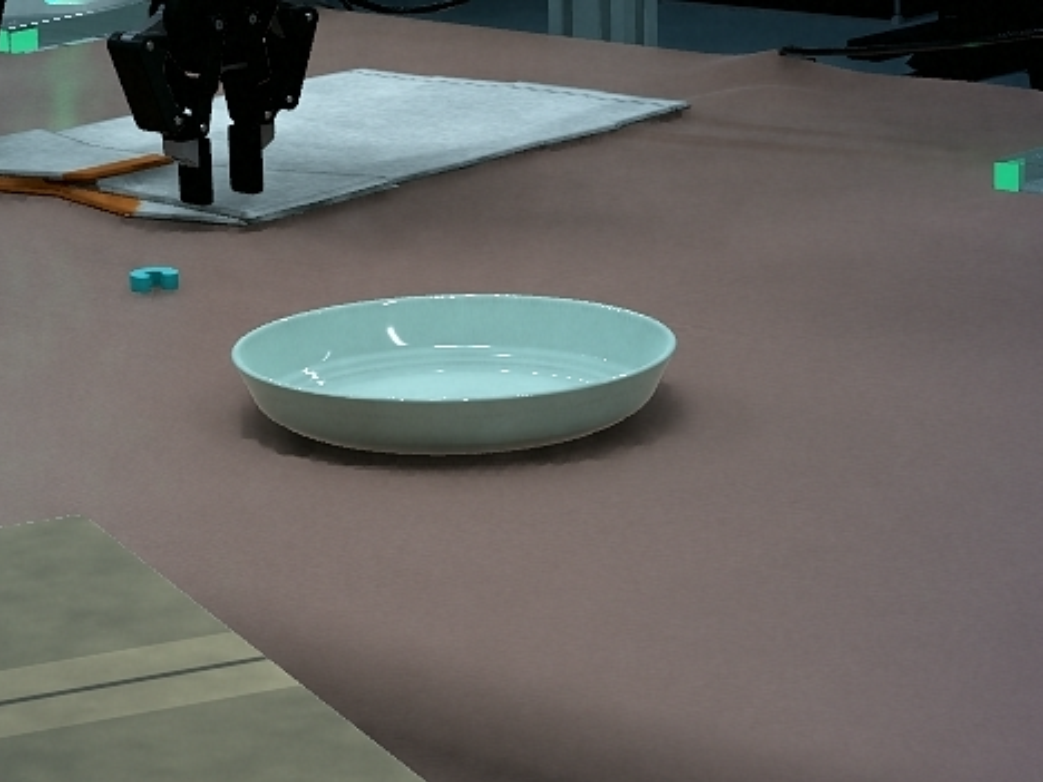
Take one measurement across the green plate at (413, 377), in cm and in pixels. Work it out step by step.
Physical size ≈ 18.4 cm
Edge pixels: (240, 374), (661, 374)
Apparent size = 661 − 240 = 421 px
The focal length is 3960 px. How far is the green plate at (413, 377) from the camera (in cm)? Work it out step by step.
Distance = focal length × physical size ÷ apparent size = 3960 × 18.4 ÷ 421 = 173.1 cm
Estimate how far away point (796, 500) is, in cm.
162.8
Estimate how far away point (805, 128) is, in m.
2.418
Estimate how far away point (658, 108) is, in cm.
246.6
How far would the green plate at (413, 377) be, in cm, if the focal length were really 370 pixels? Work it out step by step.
Distance = focal length × physical size ÷ apparent size = 370 × 18.4 ÷ 421 = 16.2 cm
